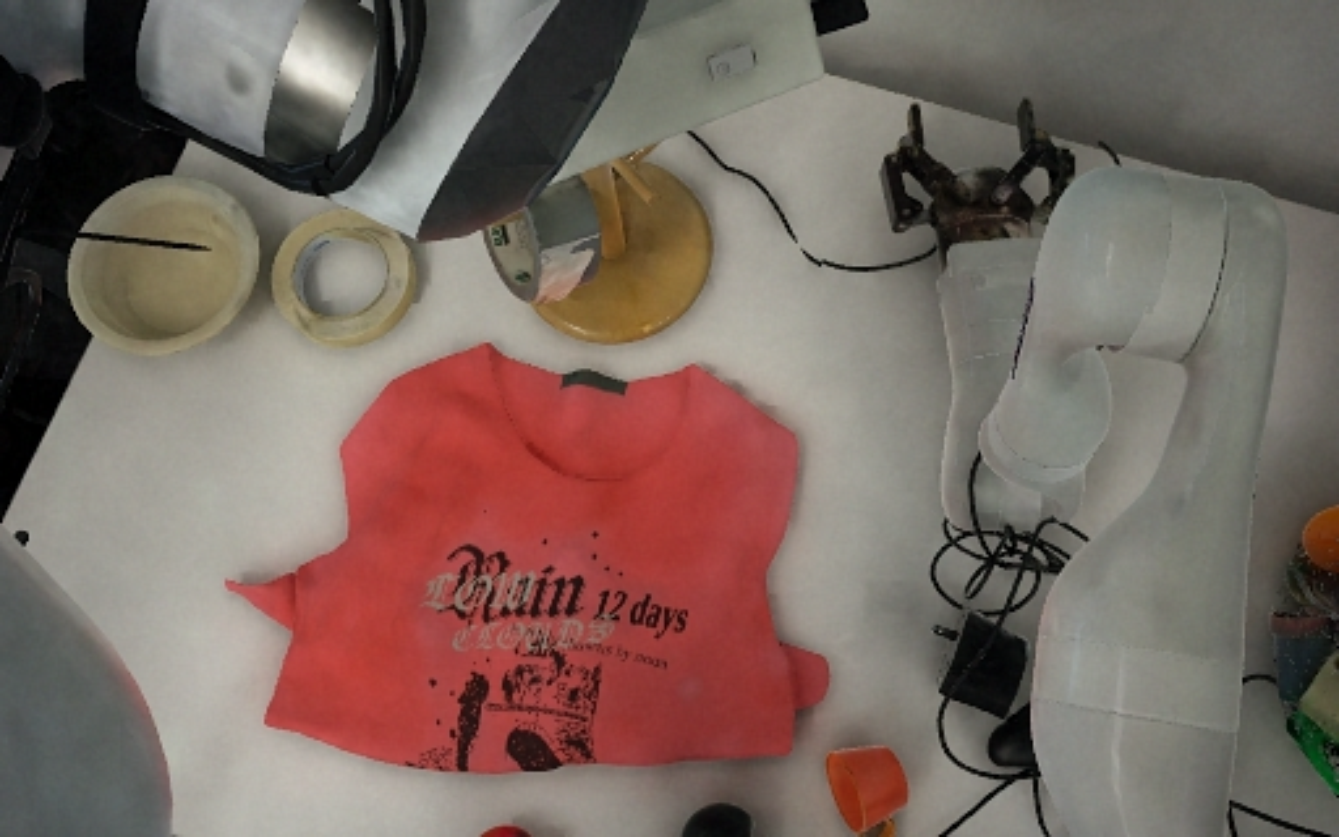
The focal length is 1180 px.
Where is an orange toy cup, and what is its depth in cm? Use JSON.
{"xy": [880, 788], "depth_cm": 82.0}
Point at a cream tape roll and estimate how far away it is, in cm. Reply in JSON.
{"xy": [325, 333], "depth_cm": 95.8}
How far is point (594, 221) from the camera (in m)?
0.846
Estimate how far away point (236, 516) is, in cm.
94.6
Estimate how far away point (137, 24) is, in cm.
28.8
